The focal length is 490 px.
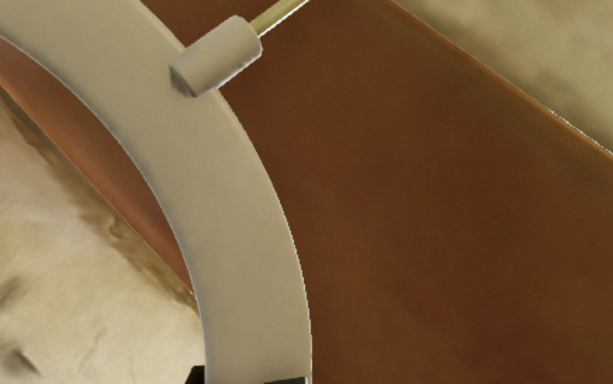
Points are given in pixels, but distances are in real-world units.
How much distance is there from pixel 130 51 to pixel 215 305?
1.54 inches

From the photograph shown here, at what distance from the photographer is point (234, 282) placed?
0.073 meters

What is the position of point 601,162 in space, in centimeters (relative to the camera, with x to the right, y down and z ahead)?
(6.2, -0.7, 10.5)

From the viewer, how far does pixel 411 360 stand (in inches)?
4.68

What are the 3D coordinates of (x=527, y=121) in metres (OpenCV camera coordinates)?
(0.049, -0.016, 0.110)

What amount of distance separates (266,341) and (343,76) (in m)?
0.072

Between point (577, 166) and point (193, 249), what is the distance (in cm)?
8.4

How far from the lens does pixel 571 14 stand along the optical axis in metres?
0.128

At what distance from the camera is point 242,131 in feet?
0.246

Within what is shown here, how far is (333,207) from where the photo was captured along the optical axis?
124mm

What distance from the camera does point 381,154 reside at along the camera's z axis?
0.120 m

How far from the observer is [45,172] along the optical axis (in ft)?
4.089

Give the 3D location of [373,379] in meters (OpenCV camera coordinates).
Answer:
(0.016, 0.045, 0.122)

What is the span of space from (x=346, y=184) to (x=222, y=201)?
0.055m

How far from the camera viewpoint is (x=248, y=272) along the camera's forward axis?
2.90 inches

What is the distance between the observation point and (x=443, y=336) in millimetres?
116
